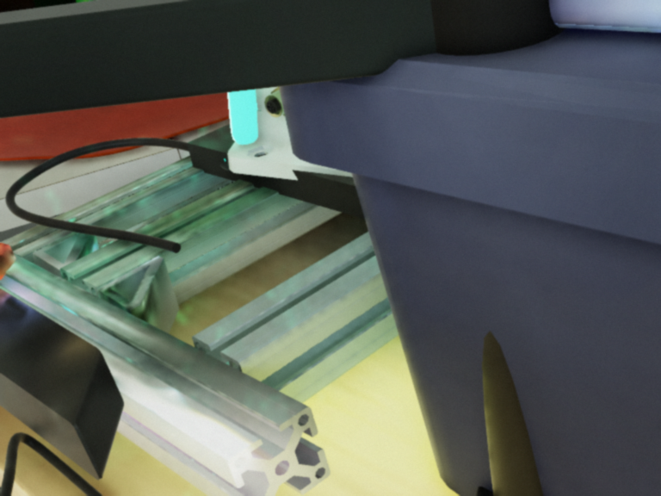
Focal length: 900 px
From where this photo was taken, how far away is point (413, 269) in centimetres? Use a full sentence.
Relative to the camera, point (413, 269) sits at a depth of 28.6cm.
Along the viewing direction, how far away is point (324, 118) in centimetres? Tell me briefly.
In this image, the depth of point (324, 118) is roughly 26.2cm.
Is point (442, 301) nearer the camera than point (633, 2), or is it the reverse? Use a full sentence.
In this photo, of point (442, 301) and point (633, 2), the one closer to the camera is point (633, 2).
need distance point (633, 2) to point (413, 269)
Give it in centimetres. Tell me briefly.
The real-world distance between point (633, 2) and point (413, 269) is approximately 11.0cm.
